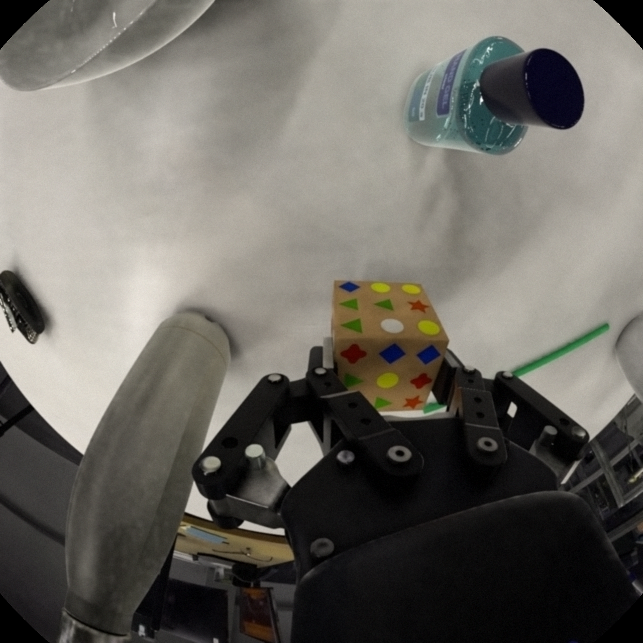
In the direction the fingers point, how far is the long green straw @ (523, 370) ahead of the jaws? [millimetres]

67 mm

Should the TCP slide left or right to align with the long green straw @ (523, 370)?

right

